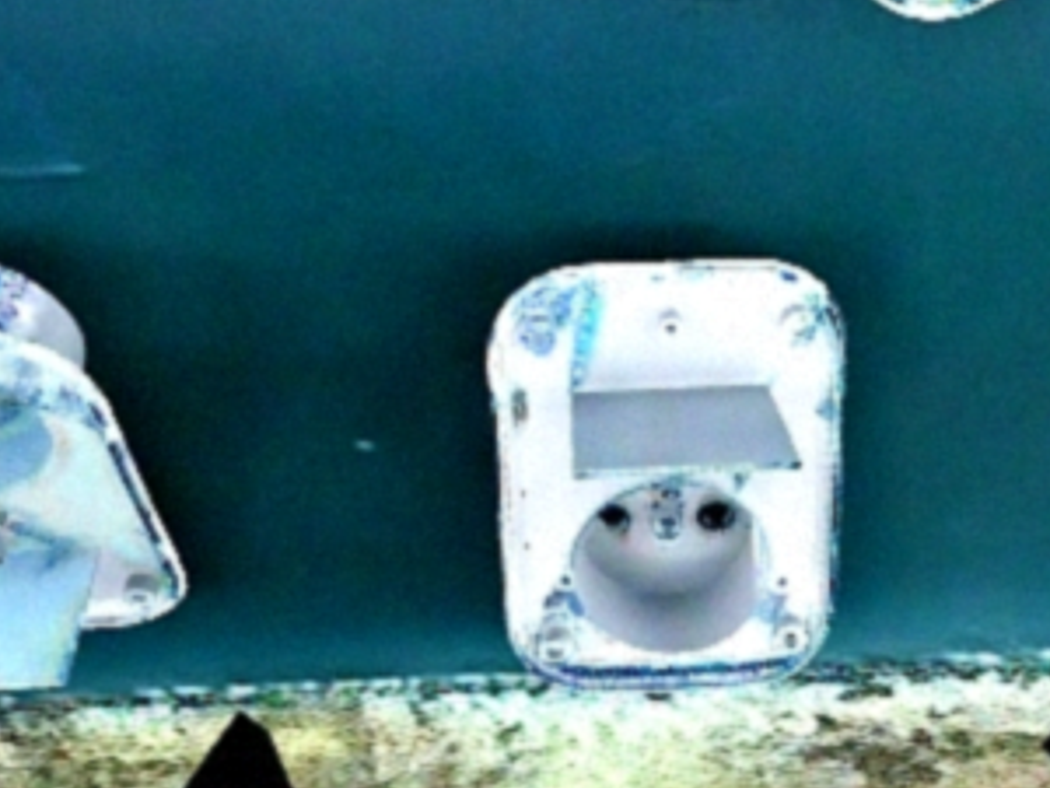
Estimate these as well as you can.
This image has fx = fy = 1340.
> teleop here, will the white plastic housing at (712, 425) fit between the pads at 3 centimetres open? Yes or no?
no
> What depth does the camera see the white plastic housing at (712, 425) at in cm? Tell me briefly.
The white plastic housing at (712, 425) sits 20.2 centimetres from the camera.
